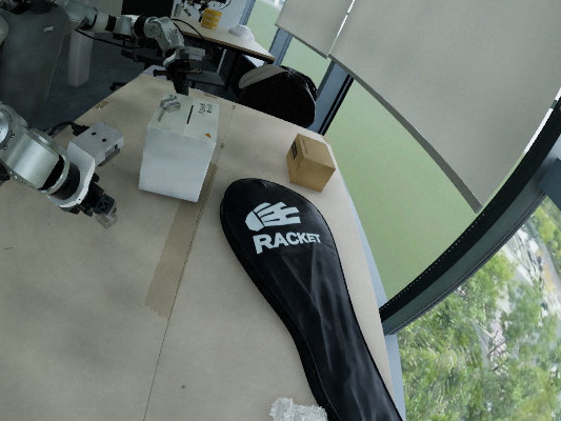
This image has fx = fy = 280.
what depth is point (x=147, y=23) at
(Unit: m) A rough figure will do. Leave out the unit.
0.53
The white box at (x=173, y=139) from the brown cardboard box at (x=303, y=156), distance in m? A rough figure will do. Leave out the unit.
0.34
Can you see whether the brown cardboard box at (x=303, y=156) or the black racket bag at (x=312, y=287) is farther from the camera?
brown cardboard box
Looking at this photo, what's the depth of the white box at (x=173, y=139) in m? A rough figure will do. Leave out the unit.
0.43
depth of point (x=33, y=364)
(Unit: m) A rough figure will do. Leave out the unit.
0.21
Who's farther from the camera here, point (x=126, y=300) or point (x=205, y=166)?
point (x=205, y=166)
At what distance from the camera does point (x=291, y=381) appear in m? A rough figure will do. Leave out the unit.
0.36
